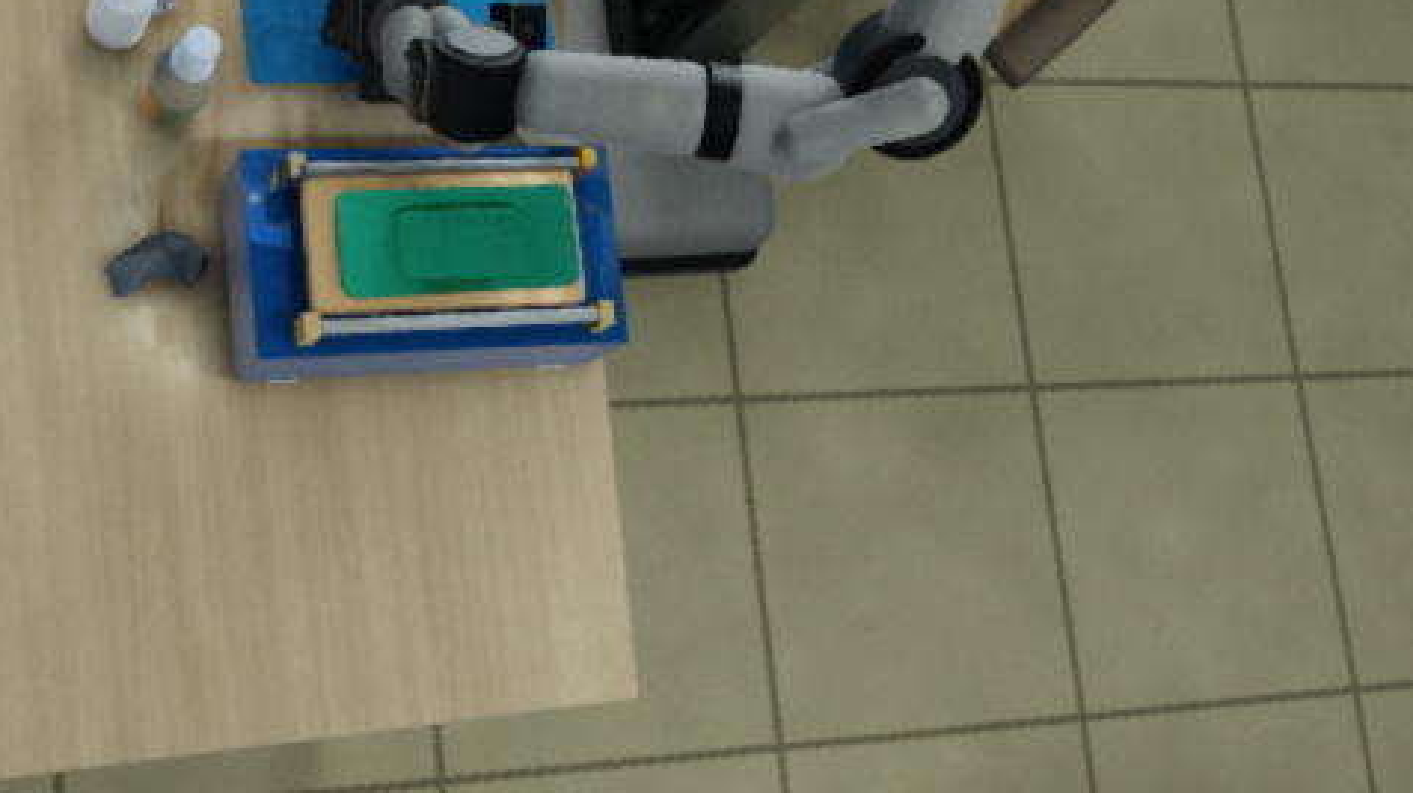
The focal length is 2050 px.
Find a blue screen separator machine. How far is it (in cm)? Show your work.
Pixel: (304, 259)
Opposite edges: (226, 268), (617, 246)
Apparent span = √((617 − 226)² + (268 − 246)²) = 392 px
Real span ≈ 28.5 cm
Depth = focal length × real span ÷ apparent span = 2050 × 28.5 ÷ 392 = 149.0 cm
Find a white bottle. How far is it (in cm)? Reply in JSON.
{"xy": [105, 19], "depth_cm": 146.7}
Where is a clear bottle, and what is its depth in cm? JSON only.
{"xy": [182, 69], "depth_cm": 142.2}
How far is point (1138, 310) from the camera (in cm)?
276.0
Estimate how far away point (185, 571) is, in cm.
143.9
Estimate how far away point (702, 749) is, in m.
2.417
